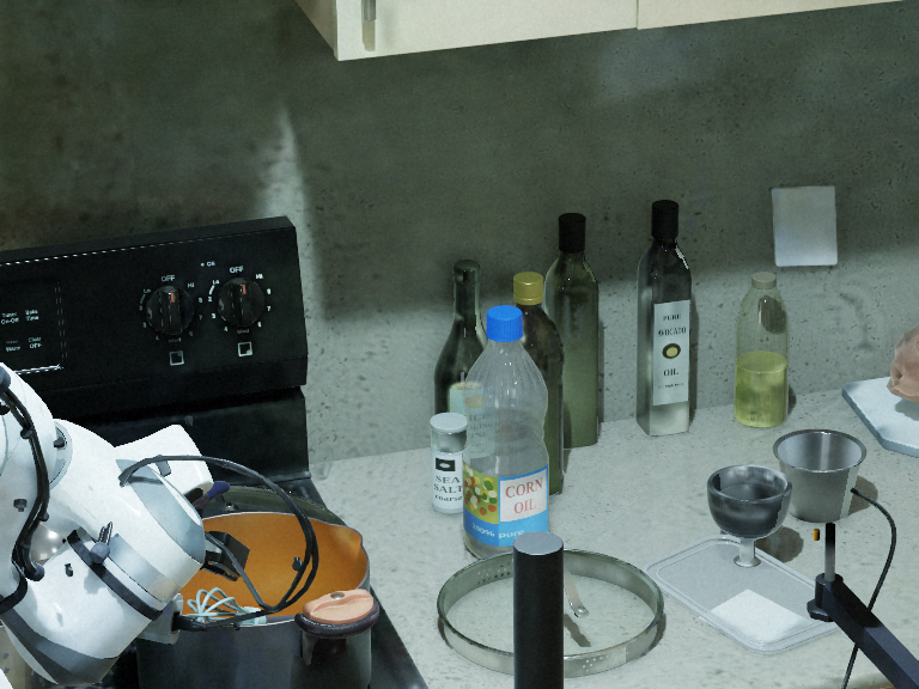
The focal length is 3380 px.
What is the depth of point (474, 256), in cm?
373.2
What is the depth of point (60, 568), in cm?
275.2
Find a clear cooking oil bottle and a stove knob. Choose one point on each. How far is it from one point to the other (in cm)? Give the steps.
Clear cooking oil bottle: pixel (504, 403), depth ≈ 347.2 cm
Stove knob: pixel (242, 310), depth ≈ 350.9 cm
Gap across the image ≈ 28.8 cm
Depth gap = 350.9 − 347.2 = 3.7 cm
Total distance = √(gap across the image² + depth gap²) = √(28.8² + 3.7²) = 29.0 cm
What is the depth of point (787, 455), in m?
3.665
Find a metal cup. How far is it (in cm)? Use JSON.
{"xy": [803, 455], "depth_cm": 367.7}
